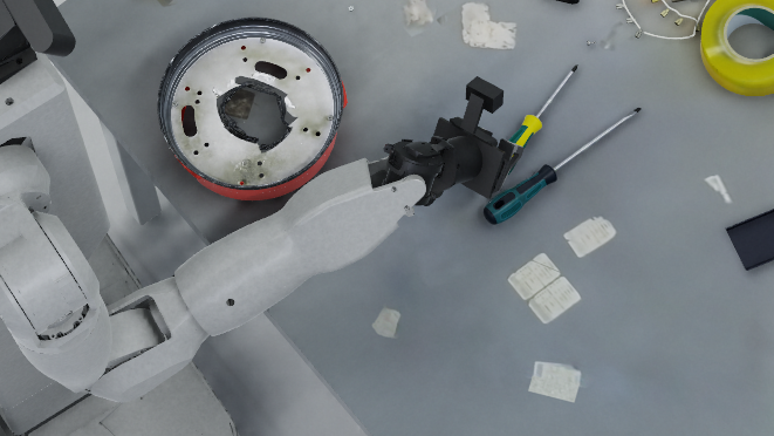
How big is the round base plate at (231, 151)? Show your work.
Physical span ≈ 23.9 cm
Edge pixels: (188, 171), (318, 41)
Span in pixels = √((318 - 188)² + (171 - 41)²) = 184 px
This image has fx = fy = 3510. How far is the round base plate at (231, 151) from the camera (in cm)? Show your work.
Distance from the camera = focal length × physical span / span in pixels = 3510 × 23.9 / 184 = 455.9 cm
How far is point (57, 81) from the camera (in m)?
3.943
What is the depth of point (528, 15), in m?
4.594
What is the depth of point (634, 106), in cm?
453.2
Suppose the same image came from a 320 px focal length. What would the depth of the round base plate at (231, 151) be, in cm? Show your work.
Distance from the camera = focal length × physical span / span in pixels = 320 × 23.9 / 184 = 41.6 cm
